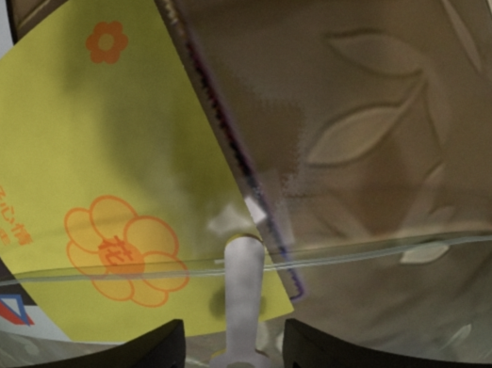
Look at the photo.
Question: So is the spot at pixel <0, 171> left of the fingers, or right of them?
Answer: left

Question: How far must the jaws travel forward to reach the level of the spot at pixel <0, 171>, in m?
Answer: about 0.018 meters

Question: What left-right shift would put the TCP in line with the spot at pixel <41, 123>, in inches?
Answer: left 2.9 inches

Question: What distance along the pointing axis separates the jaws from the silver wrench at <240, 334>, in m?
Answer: about 0.007 meters

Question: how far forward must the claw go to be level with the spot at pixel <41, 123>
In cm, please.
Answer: about 1.1 centimeters

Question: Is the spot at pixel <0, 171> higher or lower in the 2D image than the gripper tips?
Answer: higher

